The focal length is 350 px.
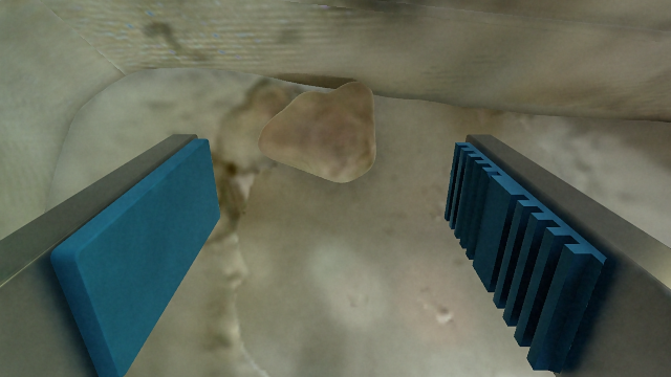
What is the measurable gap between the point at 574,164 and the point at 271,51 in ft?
0.451

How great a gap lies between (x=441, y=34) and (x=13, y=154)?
159mm

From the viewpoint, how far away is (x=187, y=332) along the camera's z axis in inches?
5.54

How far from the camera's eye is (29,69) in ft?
0.408

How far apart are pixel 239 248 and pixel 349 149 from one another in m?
0.063

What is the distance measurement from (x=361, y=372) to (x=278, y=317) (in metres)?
0.040

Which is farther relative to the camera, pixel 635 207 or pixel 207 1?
pixel 635 207

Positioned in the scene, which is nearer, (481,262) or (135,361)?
(481,262)

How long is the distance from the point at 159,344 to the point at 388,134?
130mm

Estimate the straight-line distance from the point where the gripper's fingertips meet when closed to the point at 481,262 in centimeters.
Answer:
3.9

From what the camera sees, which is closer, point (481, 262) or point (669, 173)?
point (481, 262)

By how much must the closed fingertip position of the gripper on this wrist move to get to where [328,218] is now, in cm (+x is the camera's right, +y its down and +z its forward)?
(-0.2, 1.5, 6.3)

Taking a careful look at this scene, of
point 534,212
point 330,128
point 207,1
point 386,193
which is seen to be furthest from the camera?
point 386,193

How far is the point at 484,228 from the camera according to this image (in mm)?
65

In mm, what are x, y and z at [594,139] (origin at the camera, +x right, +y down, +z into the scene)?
(113, -21, 151)

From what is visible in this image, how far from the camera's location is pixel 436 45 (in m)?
0.115

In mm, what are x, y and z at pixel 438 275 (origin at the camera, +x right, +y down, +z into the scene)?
(43, 37, 146)

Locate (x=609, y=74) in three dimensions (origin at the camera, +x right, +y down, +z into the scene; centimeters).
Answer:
(9.4, -3.9, 11.9)

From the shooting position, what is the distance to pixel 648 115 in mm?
140

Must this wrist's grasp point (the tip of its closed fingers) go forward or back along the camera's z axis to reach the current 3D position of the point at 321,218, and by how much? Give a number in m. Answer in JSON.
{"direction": "forward", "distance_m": 0.063}

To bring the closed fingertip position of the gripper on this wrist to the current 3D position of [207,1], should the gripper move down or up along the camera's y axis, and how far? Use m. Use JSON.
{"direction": "up", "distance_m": 0.056}

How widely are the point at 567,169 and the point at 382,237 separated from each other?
8.8 centimetres

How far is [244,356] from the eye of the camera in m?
0.140

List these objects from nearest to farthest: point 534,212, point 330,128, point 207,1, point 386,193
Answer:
point 534,212 → point 207,1 → point 330,128 → point 386,193

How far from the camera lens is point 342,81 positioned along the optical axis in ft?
0.474

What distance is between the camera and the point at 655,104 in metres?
0.132

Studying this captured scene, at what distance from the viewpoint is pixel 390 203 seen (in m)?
0.151
